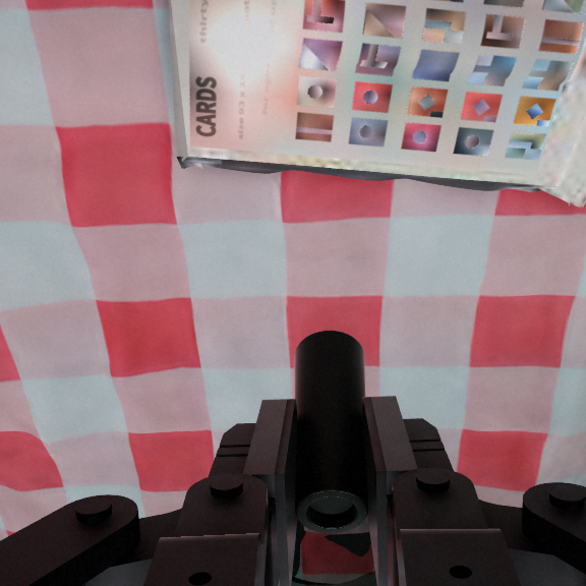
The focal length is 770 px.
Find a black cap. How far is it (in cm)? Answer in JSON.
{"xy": [330, 451], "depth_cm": 14.8}
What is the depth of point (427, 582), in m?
0.082
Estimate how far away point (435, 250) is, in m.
0.312
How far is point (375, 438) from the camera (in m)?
0.134
